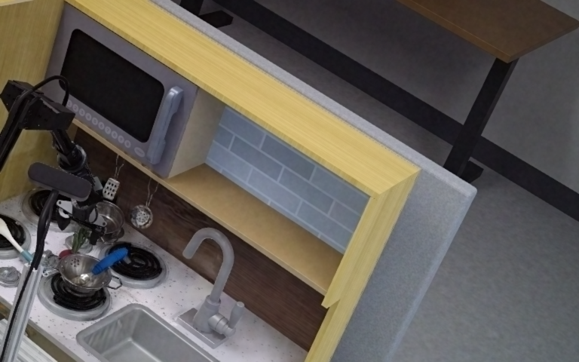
The microwave door at column 142, row 84 and the tap spout at column 216, row 296 sit about 40 centimetres from each other.
The surface at column 415, row 4 lies at roughly 374 centimetres from the camera.
From where the picture was taken, the silver skimmer at column 138, row 210 is about 219 centimetres away.
A straight line from the silver colander at column 96, row 282 to the silver slotted spatula at column 105, row 194 would be 24 centimetres long.
